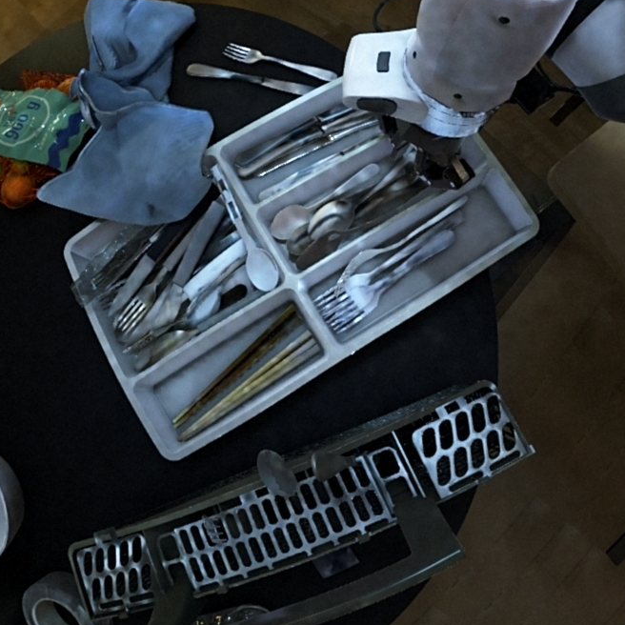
The distance from the camera to the spoon @ x=331, y=219 is 50.9 cm.
The light blue towel @ x=132, y=174 has a depth from the camera of 48.9 cm.
Looking at the grey dishwasher cutlery basket @ x=173, y=561 and pixel x=210, y=456, the one further back is pixel x=210, y=456.
From the lens, pixel x=425, y=563 is about 26.2 cm away.
Pixel x=154, y=273 lies at roughly 52.1 cm from the camera.
The depth of pixel x=2, y=224 is 56.2 cm.
Along the camera's viewing axis, pixel x=49, y=2 is 146.9 cm out.
